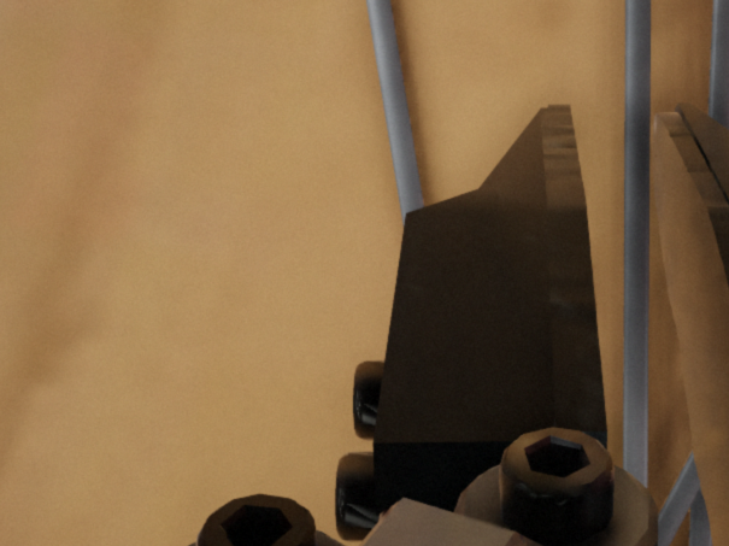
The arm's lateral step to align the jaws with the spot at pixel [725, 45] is 12mm to the right.
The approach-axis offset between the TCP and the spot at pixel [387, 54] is 12mm.
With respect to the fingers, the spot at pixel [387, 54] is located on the left.
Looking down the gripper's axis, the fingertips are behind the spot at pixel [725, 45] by 9mm.
